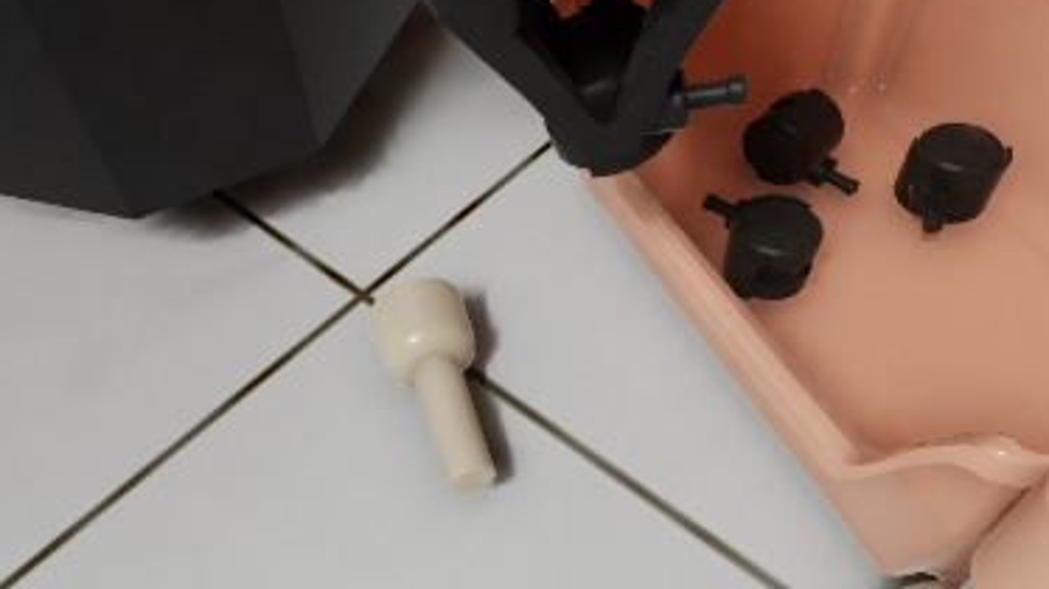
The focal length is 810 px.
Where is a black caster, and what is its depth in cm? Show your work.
Position in the image: (946, 180)
Edges: (906, 152), (989, 199)
Apparent size = √((989 − 906)² + (199 − 152)²) = 95 px
Real size ≈ 4.0 cm
Distance from the camera = focal length × real size / apparent size = 810 × 4.0 / 95 = 34.1 cm
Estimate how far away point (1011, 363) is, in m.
0.323
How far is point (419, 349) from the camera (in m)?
0.315
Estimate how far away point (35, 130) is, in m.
0.333
